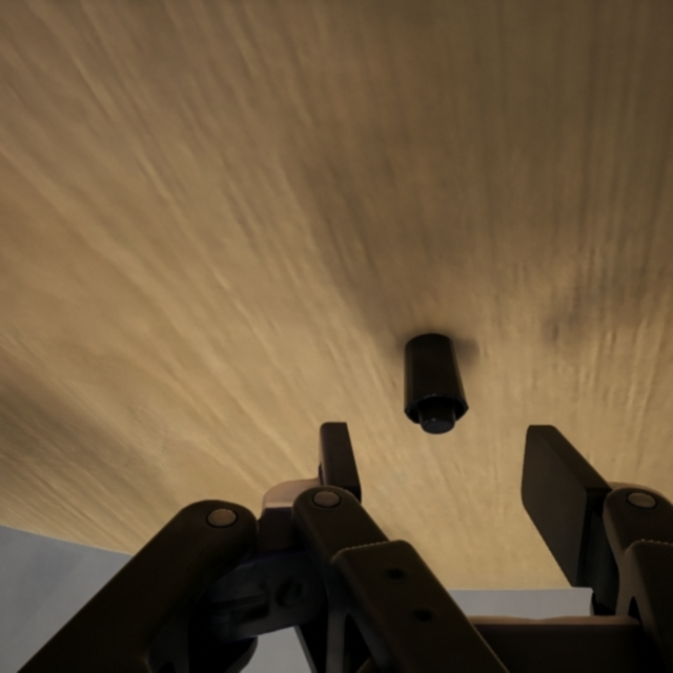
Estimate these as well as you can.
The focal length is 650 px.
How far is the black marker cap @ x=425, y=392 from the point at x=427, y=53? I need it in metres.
Around 0.091 meters.
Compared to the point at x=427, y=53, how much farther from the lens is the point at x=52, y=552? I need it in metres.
Around 0.537 meters.
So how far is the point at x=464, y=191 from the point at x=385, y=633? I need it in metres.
Around 0.107 meters.
